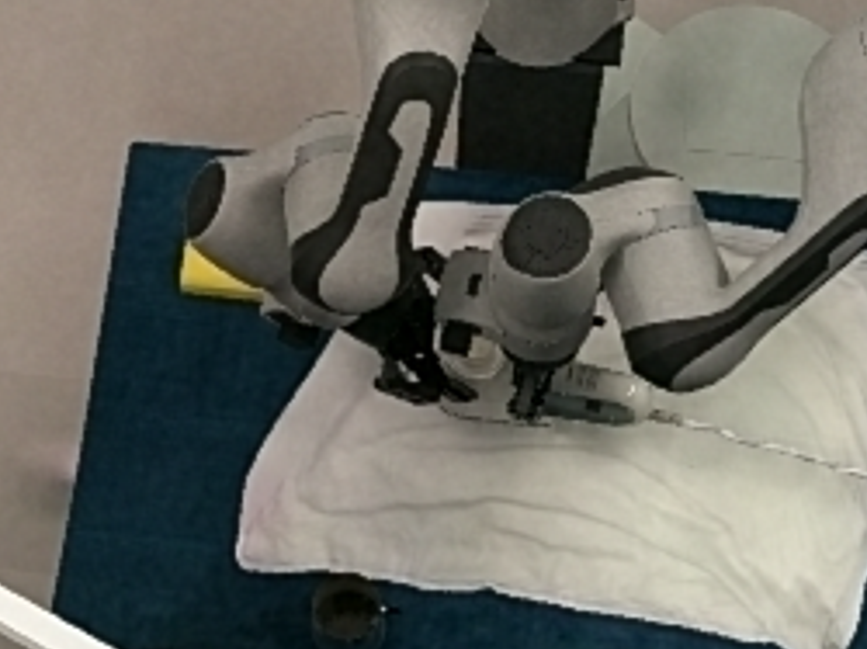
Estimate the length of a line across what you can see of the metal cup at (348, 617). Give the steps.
Real size: about 7.5 cm
Endpoints: (315, 588), (379, 645)
Size in pixels = sqrt((379 - 315)^2 + (645 - 588)^2) = 86 px
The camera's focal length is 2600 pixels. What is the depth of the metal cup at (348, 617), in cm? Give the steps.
Distance = focal length * real size / size in pixels = 2600 * 7.5 / 86 = 226.7 cm
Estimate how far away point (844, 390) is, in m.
2.402
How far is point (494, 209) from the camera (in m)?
2.501
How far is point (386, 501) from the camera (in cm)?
239.6
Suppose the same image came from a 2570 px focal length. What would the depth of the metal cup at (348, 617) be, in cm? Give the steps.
Distance = focal length * real size / size in pixels = 2570 * 7.5 / 86 = 224.1 cm
